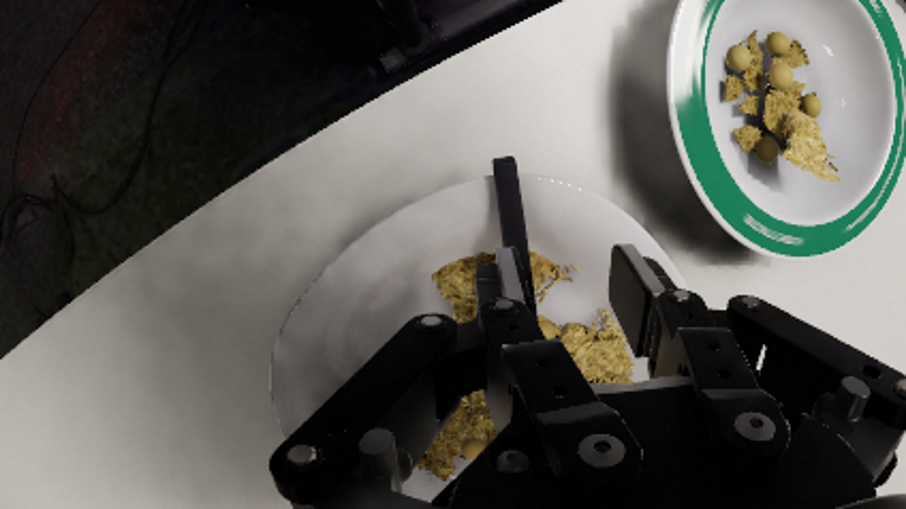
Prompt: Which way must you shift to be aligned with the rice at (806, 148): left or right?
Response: Right, as far as I can tell.

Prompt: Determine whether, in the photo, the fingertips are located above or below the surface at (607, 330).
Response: The fingertips appear above the surface at (607, 330) in the photo.

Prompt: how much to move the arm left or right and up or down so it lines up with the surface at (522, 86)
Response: Move the gripper 0.2 in left and 2.1 in up.

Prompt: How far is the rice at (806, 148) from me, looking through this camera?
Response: Depth: 8.2 in.

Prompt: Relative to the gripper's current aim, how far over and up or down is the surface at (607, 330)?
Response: Roughly 1.6 in right and 2.6 in down.

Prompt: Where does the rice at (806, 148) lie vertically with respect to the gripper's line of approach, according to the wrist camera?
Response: The rice at (806, 148) is 1.4 in up.

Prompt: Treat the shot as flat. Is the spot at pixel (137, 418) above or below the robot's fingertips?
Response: In the shot, the spot at pixel (137, 418) is below the robot's fingertips.

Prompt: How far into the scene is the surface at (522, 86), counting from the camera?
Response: It's 9.6 in away.

